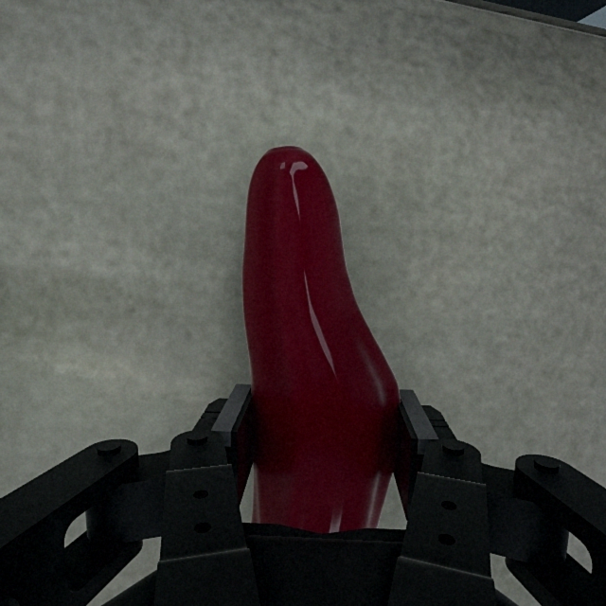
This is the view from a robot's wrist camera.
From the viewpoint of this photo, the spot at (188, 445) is 109mm away.
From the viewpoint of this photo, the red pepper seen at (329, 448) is 126mm away.
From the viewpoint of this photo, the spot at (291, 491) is 130mm away.
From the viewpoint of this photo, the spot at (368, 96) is 177mm away.
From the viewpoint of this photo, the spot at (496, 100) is 186mm away.
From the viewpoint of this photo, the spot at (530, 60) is 189mm away.
